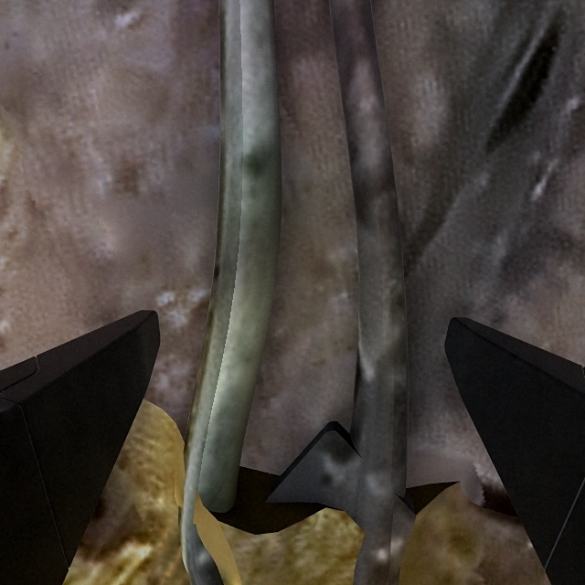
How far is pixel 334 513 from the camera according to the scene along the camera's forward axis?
12.0 cm

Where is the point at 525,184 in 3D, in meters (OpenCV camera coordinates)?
(0.069, -0.032, 0.122)

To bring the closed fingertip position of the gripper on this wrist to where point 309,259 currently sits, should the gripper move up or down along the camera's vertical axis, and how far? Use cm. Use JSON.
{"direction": "up", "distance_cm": 2.1}

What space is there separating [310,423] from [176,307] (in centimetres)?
5.5

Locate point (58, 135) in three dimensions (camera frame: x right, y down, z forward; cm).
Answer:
(-6.7, -4.5, 11.7)

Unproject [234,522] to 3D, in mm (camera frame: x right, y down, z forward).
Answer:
(-16, 65, 115)

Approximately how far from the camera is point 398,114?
0.12m

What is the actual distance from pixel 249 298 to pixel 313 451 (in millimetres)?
50

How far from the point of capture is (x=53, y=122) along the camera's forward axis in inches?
4.60

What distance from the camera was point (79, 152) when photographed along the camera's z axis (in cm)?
11.8

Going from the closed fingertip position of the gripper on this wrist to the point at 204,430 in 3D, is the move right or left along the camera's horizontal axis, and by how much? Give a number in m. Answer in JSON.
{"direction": "left", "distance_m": 0.028}

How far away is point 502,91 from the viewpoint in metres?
0.12

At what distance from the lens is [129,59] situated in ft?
0.38

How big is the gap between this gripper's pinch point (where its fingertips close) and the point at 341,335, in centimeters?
1.8

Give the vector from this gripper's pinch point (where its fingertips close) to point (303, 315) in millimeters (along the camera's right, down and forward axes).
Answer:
(0, -4, 12)

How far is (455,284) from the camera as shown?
12.5 cm

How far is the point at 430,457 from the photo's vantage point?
132 millimetres

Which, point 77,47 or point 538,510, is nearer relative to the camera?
point 538,510

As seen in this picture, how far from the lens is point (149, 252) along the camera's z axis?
0.400ft

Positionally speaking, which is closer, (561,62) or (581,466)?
(581,466)

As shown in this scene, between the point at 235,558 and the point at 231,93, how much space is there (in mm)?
124

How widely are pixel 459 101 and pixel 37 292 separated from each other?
5.35 inches

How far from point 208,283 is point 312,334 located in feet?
0.11

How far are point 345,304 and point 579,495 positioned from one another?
0.234 feet

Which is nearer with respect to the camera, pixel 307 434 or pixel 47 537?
pixel 47 537
